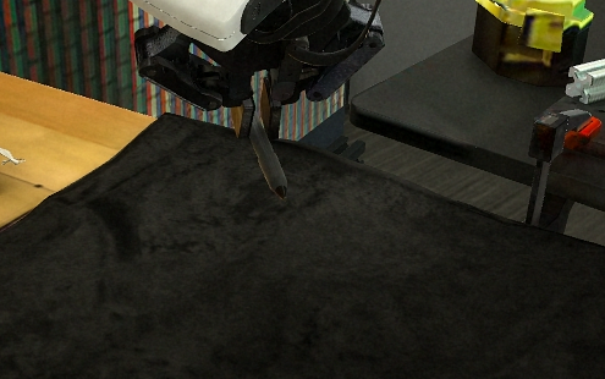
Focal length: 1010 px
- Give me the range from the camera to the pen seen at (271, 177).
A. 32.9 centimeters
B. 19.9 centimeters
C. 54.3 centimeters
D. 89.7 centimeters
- C.
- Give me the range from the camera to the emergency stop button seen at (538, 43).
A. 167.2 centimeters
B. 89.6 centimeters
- B.
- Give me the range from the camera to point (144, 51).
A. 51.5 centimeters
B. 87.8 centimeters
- A.
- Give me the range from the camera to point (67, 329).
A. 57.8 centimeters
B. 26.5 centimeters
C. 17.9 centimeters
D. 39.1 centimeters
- A.
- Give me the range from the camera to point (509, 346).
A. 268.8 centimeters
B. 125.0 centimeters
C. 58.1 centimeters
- C.
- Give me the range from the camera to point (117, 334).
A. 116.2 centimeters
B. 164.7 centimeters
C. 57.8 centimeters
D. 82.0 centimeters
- C.
